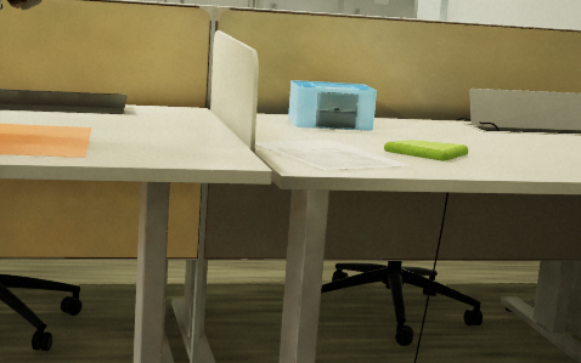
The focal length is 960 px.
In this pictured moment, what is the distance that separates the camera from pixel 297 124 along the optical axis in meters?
2.349

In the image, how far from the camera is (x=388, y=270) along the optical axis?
3.506 metres

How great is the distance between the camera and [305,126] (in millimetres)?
2349

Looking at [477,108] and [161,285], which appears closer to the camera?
[161,285]

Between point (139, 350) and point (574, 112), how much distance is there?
4.587 feet

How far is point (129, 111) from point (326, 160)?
2.086 ft

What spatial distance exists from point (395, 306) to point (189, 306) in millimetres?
725

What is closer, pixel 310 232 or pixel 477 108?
pixel 310 232

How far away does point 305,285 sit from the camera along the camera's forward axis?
216.7cm

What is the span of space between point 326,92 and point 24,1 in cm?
77.4

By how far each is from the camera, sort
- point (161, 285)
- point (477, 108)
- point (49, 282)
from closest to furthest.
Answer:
point (161, 285) → point (477, 108) → point (49, 282)

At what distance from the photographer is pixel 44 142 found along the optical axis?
1.843 metres

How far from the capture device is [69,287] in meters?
3.262

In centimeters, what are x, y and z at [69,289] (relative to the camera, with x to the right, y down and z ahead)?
(-75.3, 37.0, 326.2)

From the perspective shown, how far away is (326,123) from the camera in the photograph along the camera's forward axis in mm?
2356

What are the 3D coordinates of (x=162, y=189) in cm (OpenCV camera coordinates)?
(-27.2, 1.8, 203.2)

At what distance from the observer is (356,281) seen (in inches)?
136.68

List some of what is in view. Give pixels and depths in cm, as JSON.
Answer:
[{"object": "white paper sheet", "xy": [312, 151], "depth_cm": 202.0}, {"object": "orange folder", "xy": [17, 137], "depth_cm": 187.4}, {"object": "grey cable grommet lid", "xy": [120, 111], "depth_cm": 238.4}, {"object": "light blue desk organizer", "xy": [314, 97], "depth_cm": 233.6}]
